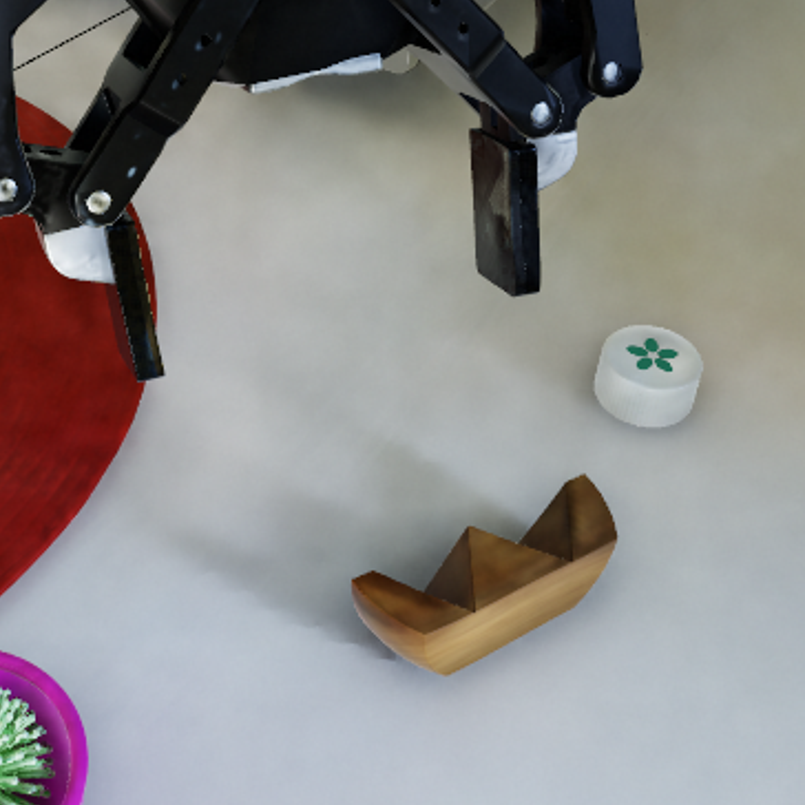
(1) To grasp the white bottle cap at pixel (666, 372), what opening width is needed?
1: 2 inches 2: 1 inch
Solution: 2
(2) What's the depth of the white bottle cap at pixel (666, 372) in this frame?
1: 15 inches 2: 9 inches 3: 26 inches
Solution: 1
